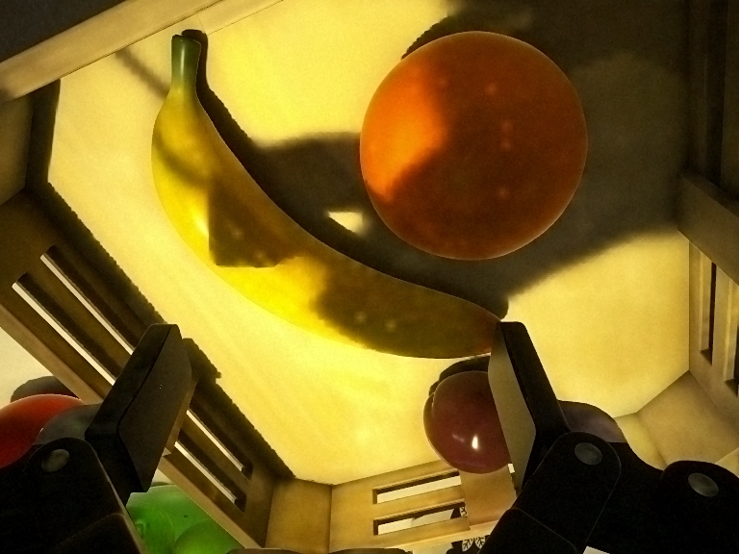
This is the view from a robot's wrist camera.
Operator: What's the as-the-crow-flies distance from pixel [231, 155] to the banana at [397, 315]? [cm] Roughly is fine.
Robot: 9 centimeters
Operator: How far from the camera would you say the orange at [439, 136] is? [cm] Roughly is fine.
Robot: 13 centimeters
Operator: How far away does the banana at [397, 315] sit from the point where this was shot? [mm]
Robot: 203 millimeters
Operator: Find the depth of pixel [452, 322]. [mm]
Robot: 212 millimeters
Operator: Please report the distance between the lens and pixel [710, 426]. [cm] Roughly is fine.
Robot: 25 centimeters
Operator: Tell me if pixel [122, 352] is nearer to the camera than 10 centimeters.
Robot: no
